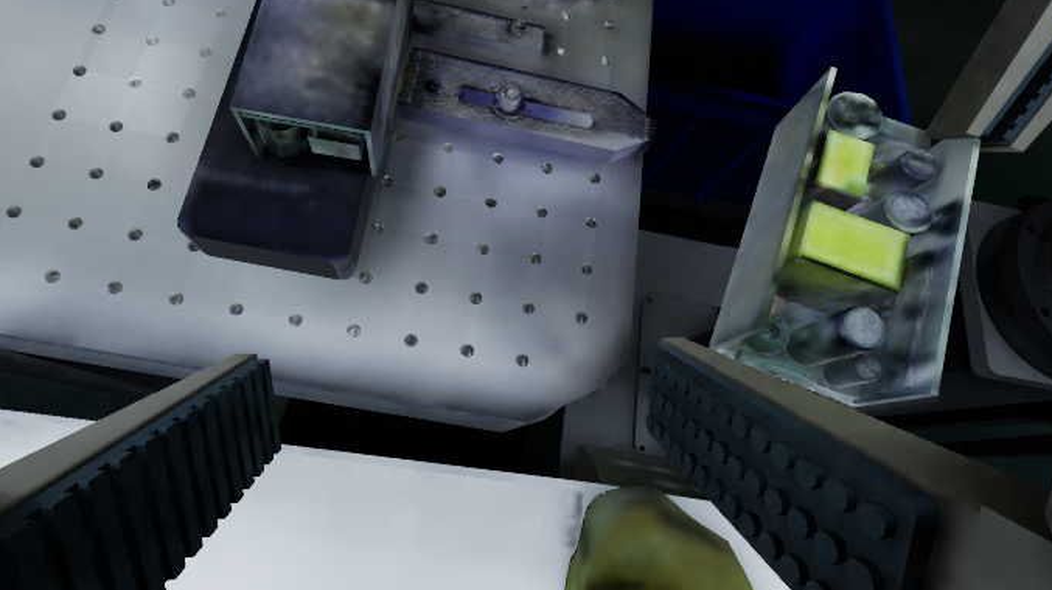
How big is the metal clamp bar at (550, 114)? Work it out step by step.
Actual size ≈ 13.0 cm
Opposite edges: (402, 81), (655, 138)
Apparent size = √((655 - 402)² + (138 - 81)²) = 259 px
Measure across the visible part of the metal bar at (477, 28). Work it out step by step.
Actual size ≈ 6.9 cm
Opposite edges: (413, 14), (542, 43)
Apparent size = √((542 - 413)² + (43 - 14)²) = 132 px
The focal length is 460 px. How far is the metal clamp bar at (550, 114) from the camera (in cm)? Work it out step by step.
Distance from the camera = focal length · actual size / apparent size = 460 · 13.0 / 259 = 23.1 cm
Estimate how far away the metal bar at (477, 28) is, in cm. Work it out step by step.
Distance from the camera = focal length · actual size / apparent size = 460 · 6.9 / 132 = 24.0 cm
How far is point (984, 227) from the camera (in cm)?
34.4
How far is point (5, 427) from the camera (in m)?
0.197
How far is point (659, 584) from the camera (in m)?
0.209
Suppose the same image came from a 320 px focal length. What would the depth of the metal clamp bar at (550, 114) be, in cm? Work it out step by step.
Distance from the camera = focal length · actual size / apparent size = 320 · 13.0 / 259 = 16.1 cm
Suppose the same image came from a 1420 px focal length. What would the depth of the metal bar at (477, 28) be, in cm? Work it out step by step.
Distance from the camera = focal length · actual size / apparent size = 1420 · 6.9 / 132 = 74.2 cm
